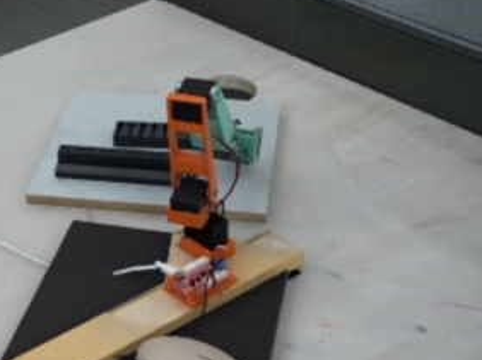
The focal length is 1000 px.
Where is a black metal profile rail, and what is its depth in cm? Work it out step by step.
Position in the image: (120, 171)
Endpoints: (113, 182), (115, 148)
Size in the image = sqrt((115 - 113)^2 + (182 - 148)^2) = 34 px
True size: about 4.3 cm
Depth = focal length * true size / size in the image = 1000 * 4.3 / 34 = 126.5 cm
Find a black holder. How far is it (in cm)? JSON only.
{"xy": [130, 128], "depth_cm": 131.2}
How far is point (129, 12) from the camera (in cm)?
168.1
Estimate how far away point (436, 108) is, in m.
1.33
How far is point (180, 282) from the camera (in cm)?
101.1
